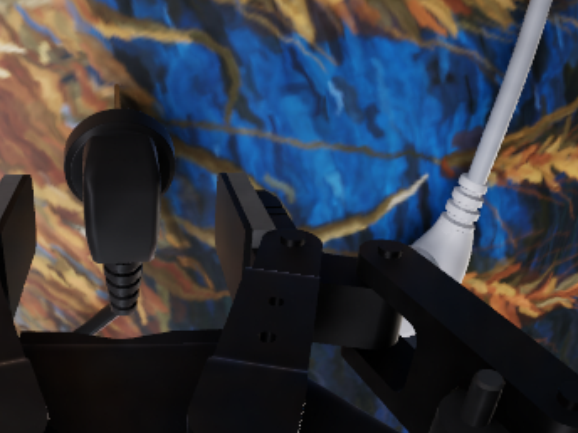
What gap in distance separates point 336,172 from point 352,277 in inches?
3.61

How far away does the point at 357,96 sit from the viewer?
0.191 m

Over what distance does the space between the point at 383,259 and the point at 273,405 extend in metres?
0.055

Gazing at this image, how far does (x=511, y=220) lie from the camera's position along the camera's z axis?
0.738ft

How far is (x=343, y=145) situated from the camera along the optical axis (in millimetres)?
198

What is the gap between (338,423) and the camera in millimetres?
72

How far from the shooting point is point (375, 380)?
0.112 meters

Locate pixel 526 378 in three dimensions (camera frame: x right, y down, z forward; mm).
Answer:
(36, 24, 82)

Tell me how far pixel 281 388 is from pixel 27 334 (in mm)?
42

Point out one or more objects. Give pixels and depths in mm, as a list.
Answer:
- black power cord plug (123, 187): 146 mm

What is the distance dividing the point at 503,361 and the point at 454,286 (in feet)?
0.072

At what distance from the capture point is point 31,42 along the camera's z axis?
164mm

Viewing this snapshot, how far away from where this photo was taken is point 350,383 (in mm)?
254

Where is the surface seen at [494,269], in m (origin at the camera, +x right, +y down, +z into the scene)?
(0.085, 0.022, 0.235)

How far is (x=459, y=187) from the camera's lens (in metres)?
0.207
